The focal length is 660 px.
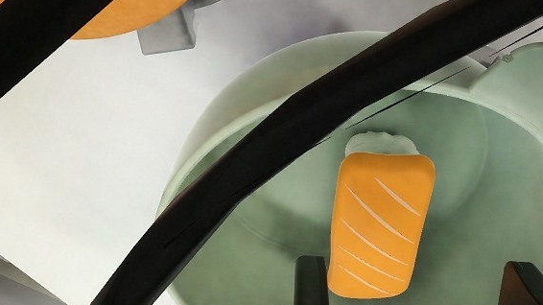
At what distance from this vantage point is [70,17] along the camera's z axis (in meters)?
0.042

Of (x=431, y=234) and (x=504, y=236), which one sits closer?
(x=504, y=236)

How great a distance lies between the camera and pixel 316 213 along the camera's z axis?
236 mm

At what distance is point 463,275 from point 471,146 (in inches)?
1.82

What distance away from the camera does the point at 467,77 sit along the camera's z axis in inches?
6.32

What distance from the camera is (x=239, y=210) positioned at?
23.5 centimetres

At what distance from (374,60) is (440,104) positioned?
0.496 feet

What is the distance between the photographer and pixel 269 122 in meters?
0.063

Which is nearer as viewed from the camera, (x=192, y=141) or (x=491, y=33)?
(x=491, y=33)

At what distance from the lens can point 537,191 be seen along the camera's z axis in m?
0.201

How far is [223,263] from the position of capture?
0.229 m

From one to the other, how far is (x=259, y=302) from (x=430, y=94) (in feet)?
0.304

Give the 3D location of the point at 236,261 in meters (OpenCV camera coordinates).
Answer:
(-0.012, 0.039, 0.234)

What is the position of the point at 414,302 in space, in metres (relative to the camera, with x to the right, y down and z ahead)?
(0.051, 0.054, 0.236)

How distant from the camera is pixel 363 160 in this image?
19.0cm

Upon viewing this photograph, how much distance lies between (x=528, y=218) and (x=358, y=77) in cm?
16.6
